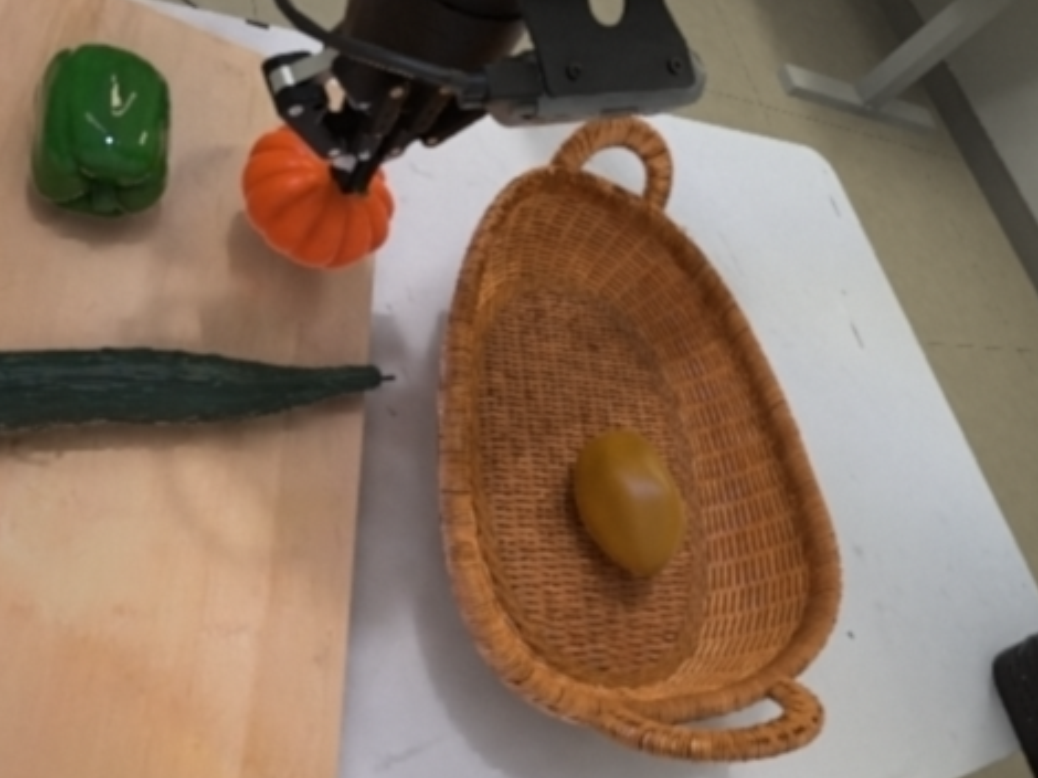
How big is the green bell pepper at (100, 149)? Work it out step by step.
Real size ~ 8.9 cm
Opposite edges: (96, 216), (108, 44)
Apparent size = sqrt((108 - 96)**2 + (216 - 44)**2) = 172 px
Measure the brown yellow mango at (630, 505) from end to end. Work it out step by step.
Real size ~ 9.0 cm
Opposite edges: (596, 437), (662, 570)
Apparent size = sqrt((662 - 596)**2 + (570 - 437)**2) = 148 px
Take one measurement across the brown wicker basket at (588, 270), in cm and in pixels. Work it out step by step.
Real size ~ 34.5 cm
Opposite edges: (510, 181), (715, 763)
Apparent size = sqrt((715 - 510)**2 + (763 - 181)**2) = 617 px
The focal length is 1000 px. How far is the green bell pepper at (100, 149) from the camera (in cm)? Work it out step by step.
Distance from the camera = focal length * real size / apparent size = 1000 * 8.9 / 172 = 51.7 cm
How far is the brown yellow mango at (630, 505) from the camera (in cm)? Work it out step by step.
Distance from the camera = focal length * real size / apparent size = 1000 * 9.0 / 148 = 60.8 cm
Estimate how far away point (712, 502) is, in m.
0.691
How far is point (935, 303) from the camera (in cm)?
226.2
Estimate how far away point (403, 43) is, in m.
0.401
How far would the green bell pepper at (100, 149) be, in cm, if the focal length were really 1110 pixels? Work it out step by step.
Distance from the camera = focal length * real size / apparent size = 1110 * 8.9 / 172 = 57.4 cm
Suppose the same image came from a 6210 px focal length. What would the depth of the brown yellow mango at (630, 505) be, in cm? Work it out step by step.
Distance from the camera = focal length * real size / apparent size = 6210 * 9.0 / 148 = 377.6 cm
